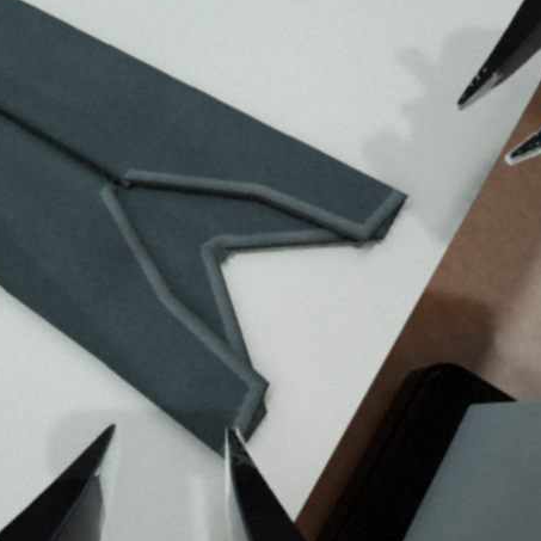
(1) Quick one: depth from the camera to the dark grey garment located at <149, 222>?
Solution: Close to 19.9 cm.
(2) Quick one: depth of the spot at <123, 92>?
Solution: Close to 22.7 cm.
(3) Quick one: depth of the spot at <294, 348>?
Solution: Close to 18.9 cm.
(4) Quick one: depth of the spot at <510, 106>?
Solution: Close to 26.8 cm.
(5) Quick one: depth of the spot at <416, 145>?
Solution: Close to 24.8 cm.
